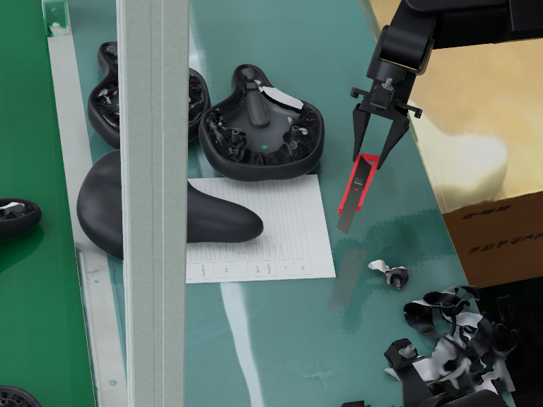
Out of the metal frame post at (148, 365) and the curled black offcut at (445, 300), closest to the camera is the metal frame post.
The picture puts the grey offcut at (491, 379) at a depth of 1.98 m.
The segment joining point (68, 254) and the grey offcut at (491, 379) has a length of 0.63 m.
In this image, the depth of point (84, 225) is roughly 2.10 m.
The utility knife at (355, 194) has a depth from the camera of 2.09 m.
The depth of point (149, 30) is 0.89 m.
